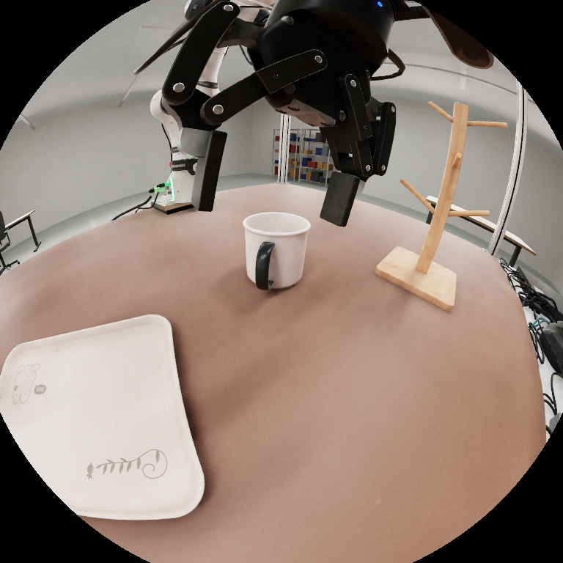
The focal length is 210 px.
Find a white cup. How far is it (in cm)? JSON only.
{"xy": [272, 239], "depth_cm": 26.1}
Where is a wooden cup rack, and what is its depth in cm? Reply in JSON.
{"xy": [434, 279], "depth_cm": 33.8}
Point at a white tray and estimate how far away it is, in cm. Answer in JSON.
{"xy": [127, 439], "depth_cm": 11.4}
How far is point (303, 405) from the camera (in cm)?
17.0
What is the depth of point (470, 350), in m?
0.210
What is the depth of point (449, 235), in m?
0.657
